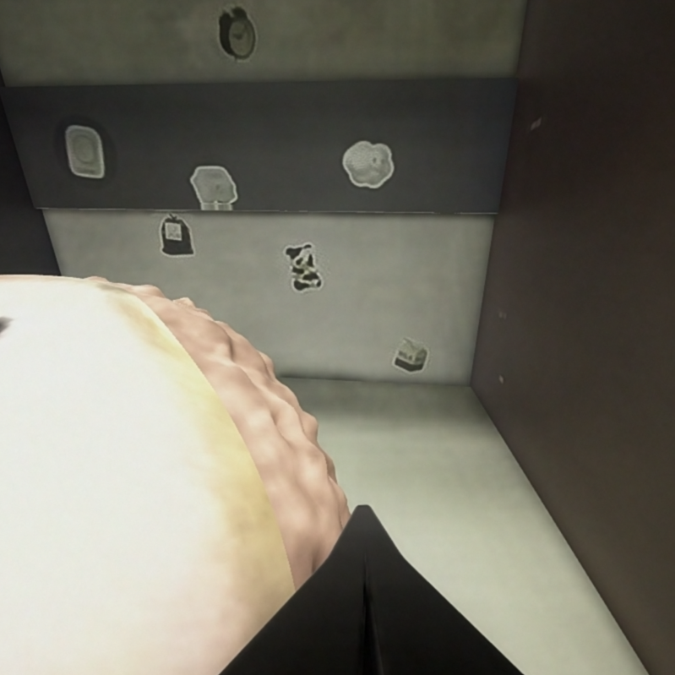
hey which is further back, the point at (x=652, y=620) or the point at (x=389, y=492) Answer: The point at (x=389, y=492)
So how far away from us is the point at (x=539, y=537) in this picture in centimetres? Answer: 17 centimeters
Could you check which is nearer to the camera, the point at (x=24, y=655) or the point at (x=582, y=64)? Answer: The point at (x=24, y=655)
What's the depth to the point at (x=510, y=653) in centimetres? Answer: 13 centimeters
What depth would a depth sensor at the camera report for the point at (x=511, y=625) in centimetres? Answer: 14 centimeters
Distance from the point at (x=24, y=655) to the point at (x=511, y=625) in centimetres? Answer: 18 centimeters
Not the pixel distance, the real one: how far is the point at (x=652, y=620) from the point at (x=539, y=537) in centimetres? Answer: 5 centimeters
